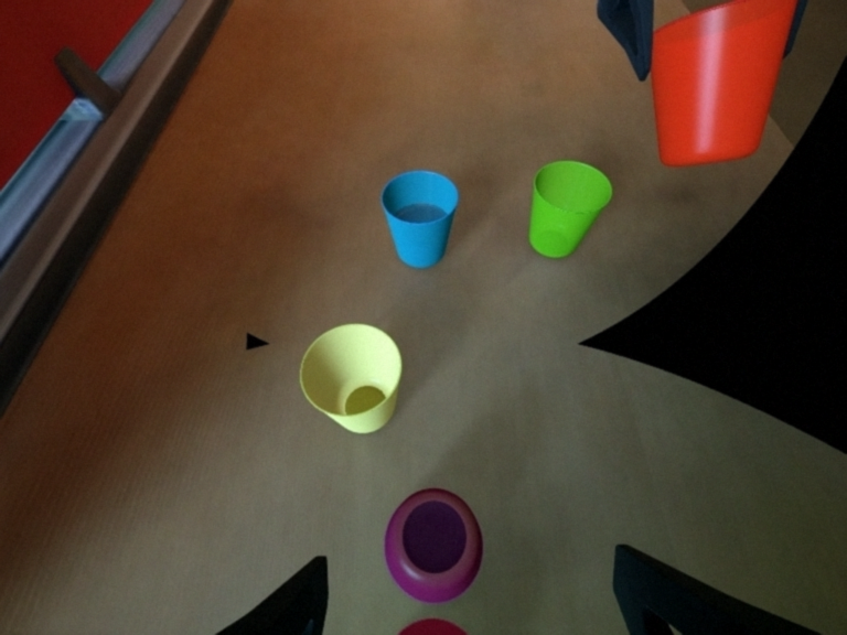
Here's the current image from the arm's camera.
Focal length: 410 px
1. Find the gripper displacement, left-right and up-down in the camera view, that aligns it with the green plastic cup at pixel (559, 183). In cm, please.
13.8 right, 16.5 up
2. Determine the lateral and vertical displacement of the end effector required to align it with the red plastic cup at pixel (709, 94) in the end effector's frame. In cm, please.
15.9 right, 18.2 up
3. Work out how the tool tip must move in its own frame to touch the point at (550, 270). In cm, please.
13.1 right, 6.9 up, 36.2 forward
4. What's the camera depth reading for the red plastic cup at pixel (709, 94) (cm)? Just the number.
24.4
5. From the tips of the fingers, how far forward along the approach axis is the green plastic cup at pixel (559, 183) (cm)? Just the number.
36.8
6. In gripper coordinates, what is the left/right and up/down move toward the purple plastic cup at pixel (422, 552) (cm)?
1.3 left, 8.9 down
